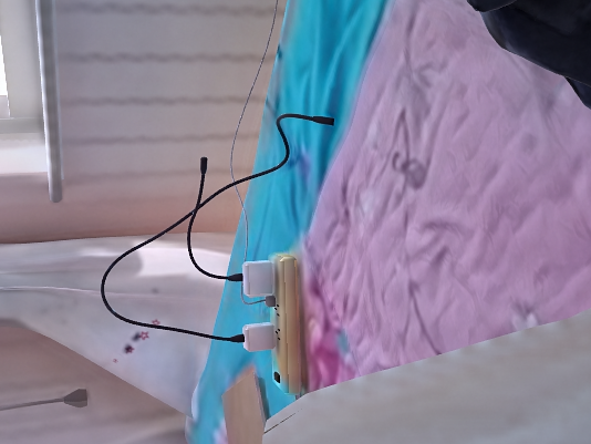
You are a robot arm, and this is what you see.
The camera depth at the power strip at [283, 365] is 97.1 cm.
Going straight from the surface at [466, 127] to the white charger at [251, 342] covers 51.9 cm.
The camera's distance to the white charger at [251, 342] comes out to 98.5 cm.
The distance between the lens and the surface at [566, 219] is 45.7 cm.
